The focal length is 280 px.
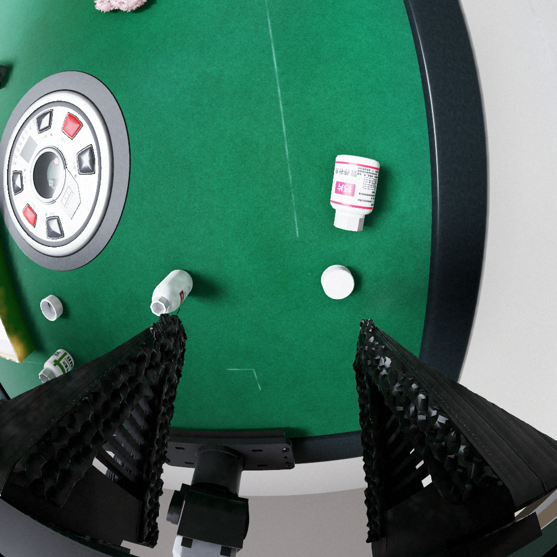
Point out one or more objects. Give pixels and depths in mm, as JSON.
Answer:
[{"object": "small white medicine bottle", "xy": [354, 179], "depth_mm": 200}]

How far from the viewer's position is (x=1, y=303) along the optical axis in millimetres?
260

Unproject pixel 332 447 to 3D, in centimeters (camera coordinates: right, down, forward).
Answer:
(7.7, 24.2, 35.3)

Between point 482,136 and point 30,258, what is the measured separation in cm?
53.1

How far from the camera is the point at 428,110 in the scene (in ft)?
0.659

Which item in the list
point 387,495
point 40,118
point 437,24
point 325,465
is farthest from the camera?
point 325,465

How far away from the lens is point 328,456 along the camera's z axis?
363 millimetres

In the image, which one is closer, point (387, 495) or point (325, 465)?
point (387, 495)

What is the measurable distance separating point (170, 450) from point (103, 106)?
43.3 cm

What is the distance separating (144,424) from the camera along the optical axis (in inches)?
2.87

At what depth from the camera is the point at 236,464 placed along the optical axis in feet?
1.018

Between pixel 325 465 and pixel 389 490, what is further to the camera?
pixel 325 465

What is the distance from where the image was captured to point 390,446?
2.71 inches

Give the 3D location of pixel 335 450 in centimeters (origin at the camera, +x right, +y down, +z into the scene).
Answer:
(8.3, 25.0, 35.6)

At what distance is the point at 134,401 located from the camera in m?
0.060

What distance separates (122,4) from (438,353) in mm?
505

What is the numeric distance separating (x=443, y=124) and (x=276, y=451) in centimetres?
41.1

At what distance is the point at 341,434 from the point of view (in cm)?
35.1
